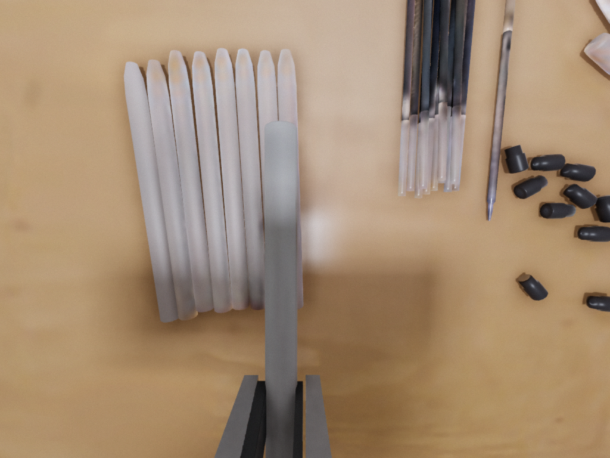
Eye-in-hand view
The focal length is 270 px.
Of the two, the white pen barrel near (171, 170) and the spot at pixel (255, 390), which is closest to the camera? Answer: spot at pixel (255, 390)
Check whether the distance from the camera to the spot at pixel (204, 162) is below 0.054m. Answer: no
distance from camera to the spot at pixel (237, 281) in m? Leave out the unit. Answer: 0.134
What's the z-distance of the black pen end plug near (597, 300) from the camera in m? Leave out the unit. Answer: 0.141
Need depth of the spot at pixel (300, 306) from the camera. (Unit: m) Leave out the unit. Answer: 0.137
Does the spot at pixel (596, 232) lie beyond 0.09m of the camera? Answer: yes
